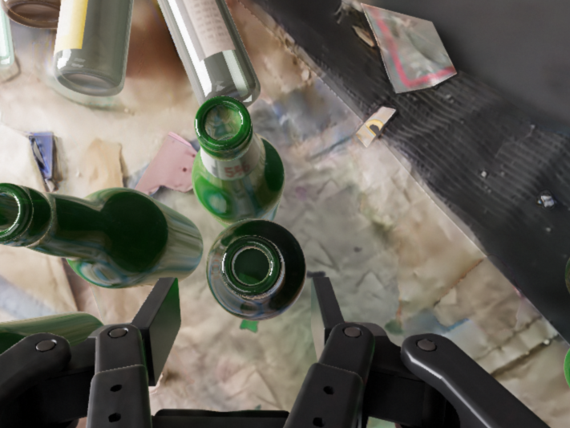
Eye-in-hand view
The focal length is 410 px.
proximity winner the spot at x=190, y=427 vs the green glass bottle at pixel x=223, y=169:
the spot at x=190, y=427
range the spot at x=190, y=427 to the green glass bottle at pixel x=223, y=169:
146 mm
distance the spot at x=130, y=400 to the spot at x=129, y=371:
10 mm
